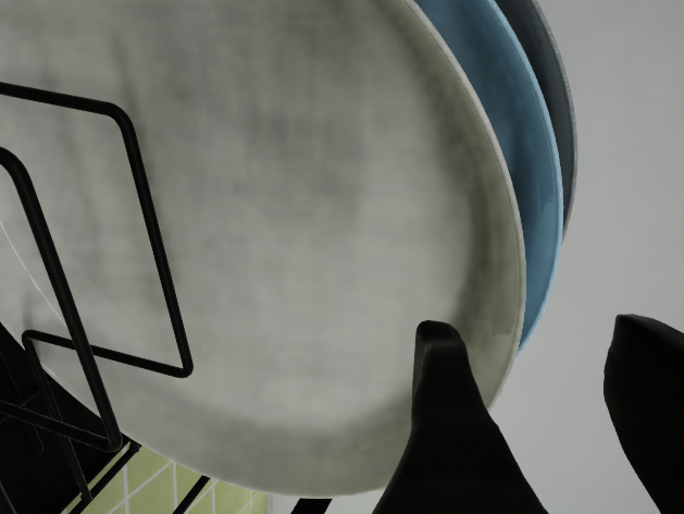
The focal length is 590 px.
The nearer to the camera, of point column 132, row 329 and the black dish rack at column 75, row 323, is the black dish rack at column 75, row 323.
The depth of point column 280, row 196 is 6.2 in.
The black dish rack at column 75, row 323 lies at a distance from point column 475, row 210 of about 3.6 in.
The z-distance from the camera to point column 575, row 353 is 13.7 in.
From point column 526, row 223 to point column 575, row 353 it is 8.5 in.
Point column 526, row 223 has a depth from the camera of 6.4 in.
The distance separating point column 273, row 173 and point column 133, row 39 is roughly 1.9 in.
